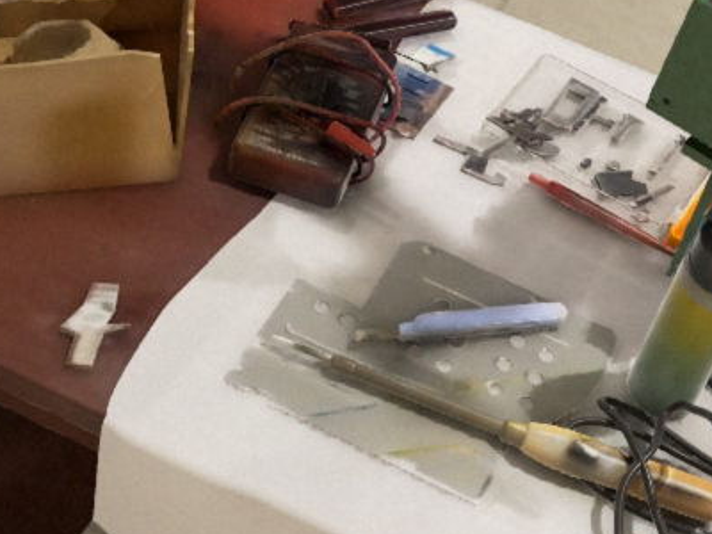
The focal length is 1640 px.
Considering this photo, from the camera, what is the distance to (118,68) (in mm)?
840

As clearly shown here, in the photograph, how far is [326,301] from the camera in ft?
2.874

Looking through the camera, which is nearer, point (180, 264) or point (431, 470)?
point (431, 470)

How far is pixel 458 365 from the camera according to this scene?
2.830 feet

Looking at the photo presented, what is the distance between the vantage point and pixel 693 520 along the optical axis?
82.6 cm

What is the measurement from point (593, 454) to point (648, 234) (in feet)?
0.566

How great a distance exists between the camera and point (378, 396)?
84.1cm

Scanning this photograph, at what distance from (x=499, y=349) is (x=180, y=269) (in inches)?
6.92

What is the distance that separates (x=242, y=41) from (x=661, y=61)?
130.6 cm

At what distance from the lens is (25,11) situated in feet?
3.129

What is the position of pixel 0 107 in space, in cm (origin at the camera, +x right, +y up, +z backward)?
(-18.4, 8.2, -83.9)

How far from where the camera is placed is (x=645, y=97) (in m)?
1.027

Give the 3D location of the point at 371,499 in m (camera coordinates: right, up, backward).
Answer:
(0.007, -0.114, -0.803)

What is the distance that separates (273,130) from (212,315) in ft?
0.402

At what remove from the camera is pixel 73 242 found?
87.8 centimetres

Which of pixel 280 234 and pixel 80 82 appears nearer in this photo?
pixel 80 82

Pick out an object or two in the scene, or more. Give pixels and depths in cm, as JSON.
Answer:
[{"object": "open brown cardboard box", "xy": [47, 63], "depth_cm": 82.5}, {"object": "yellow green bottle", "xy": [691, 312], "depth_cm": 80.1}, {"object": "black multimeter", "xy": [273, 143], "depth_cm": 91.4}]

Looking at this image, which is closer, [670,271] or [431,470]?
[431,470]
